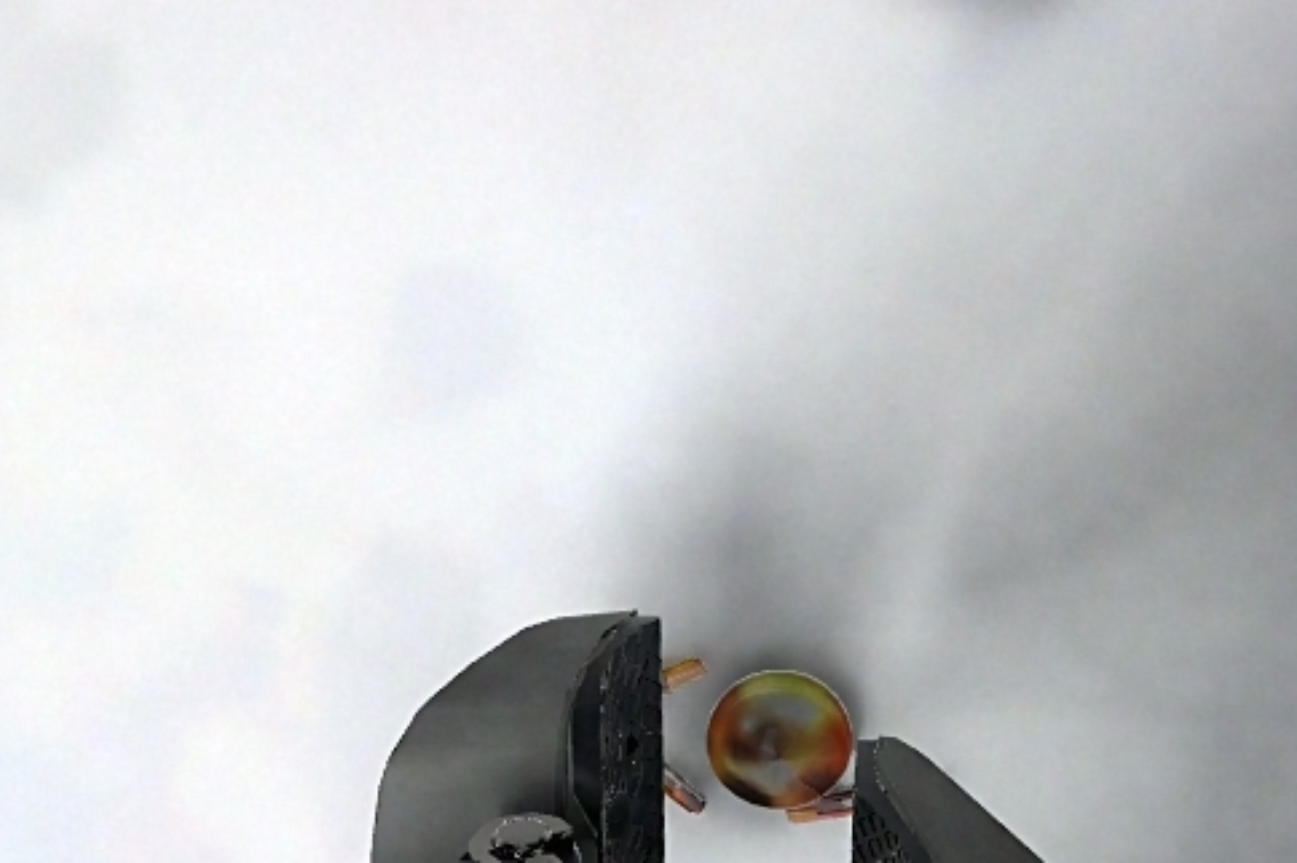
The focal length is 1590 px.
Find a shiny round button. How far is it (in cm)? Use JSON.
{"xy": [748, 746], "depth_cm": 20.9}
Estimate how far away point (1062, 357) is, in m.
0.204
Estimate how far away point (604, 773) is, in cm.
15.0
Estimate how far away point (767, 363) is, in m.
0.204
